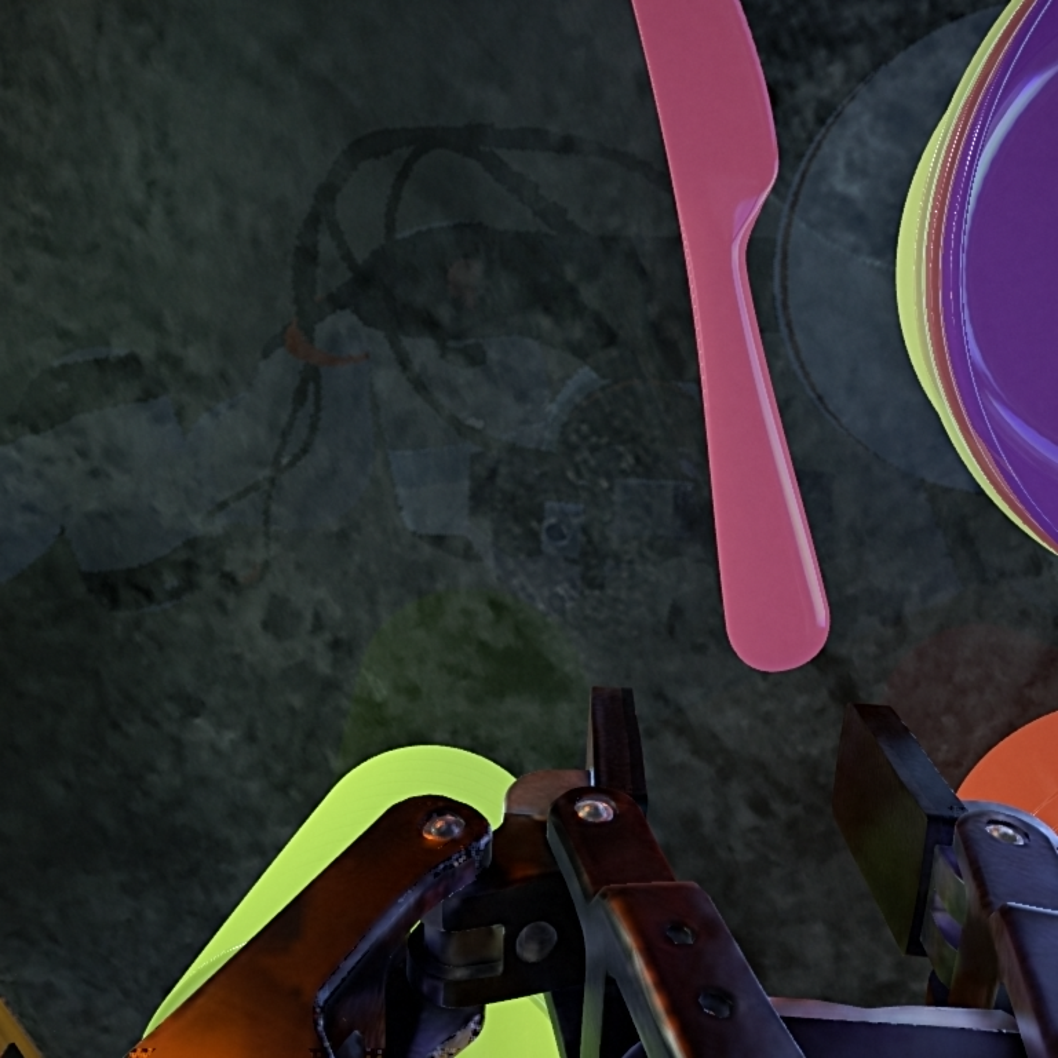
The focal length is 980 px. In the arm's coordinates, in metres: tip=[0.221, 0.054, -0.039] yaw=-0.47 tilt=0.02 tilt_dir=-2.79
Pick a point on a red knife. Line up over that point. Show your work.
Red knife: at (741, 420)
Going straight down, the gripper lands at: (689, 639)
Error right in the picture ≈ 0.005 m
Error up in the picture ≈ 0.052 m
Picture right, in the arm's axes = (cos(yaw), sin(yaw)) = (cos(-0.47), sin(-0.47)) = (0.892, -0.453)
Picture up, in the arm's axes = (-sin(yaw), cos(yaw)) = (0.453, 0.892)
Move = error right × picture right + error up × picture up = 0.005 × (0.892, -0.453) + 0.052 × (0.453, 0.892) = (0.028, 0.044) m
New position = tip + move = (0.221, 0.054) + (0.028, 0.044) = (0.249, 0.098) m
Distance to move = √(0.028² + 0.044²) = 0.052 m
Lined up to begin with (within 0.02 m)? 0.052 ≥ 0.02, so no
